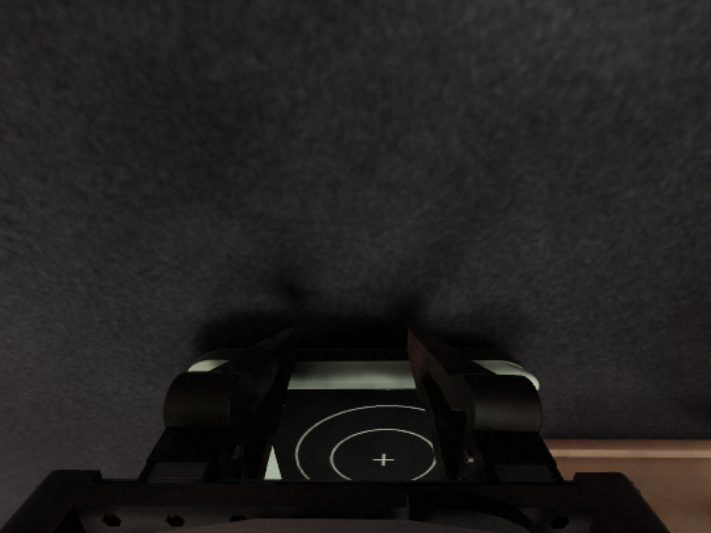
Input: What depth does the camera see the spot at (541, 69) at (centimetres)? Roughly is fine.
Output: 13 centimetres
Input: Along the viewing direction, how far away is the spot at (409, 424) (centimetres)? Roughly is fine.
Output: 19 centimetres
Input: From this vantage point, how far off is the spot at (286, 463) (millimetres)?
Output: 209 millimetres
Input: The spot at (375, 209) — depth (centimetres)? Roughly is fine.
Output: 16 centimetres
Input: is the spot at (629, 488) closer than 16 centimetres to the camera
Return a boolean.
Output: true
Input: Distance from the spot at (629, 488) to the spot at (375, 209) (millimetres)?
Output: 121 millimetres
